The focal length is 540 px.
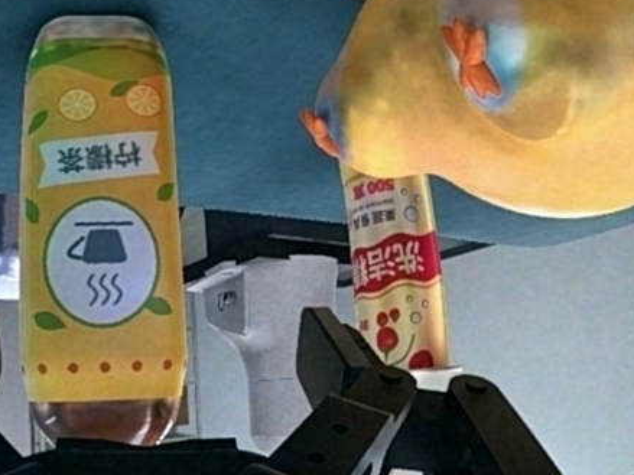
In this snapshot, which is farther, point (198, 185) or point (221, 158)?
point (198, 185)

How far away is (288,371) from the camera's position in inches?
23.93

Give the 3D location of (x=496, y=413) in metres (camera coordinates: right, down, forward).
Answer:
(0.037, 0.033, 0.102)

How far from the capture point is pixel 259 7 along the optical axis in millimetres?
219

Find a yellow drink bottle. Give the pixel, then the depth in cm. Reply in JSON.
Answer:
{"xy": [124, 228], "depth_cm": 17.5}

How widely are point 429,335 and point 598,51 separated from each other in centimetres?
23.1

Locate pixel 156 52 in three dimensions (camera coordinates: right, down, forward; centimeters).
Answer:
(-6.1, -7.5, 20.2)

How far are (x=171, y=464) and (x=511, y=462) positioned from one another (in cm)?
5.9

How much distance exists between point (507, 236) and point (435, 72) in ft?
2.09

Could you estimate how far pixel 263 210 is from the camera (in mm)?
504

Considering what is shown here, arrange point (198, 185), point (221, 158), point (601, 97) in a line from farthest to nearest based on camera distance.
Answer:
point (198, 185)
point (221, 158)
point (601, 97)

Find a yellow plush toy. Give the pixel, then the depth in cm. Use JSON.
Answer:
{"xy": [620, 19], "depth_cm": 10.1}

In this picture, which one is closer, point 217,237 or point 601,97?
point 601,97

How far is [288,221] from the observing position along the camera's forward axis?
623 millimetres

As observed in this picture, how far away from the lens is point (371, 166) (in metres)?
0.17

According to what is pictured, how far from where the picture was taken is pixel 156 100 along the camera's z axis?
0.20 metres

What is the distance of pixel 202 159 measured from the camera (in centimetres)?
37.0

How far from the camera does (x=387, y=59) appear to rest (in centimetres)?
15.5

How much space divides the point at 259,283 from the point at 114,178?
1.479 ft
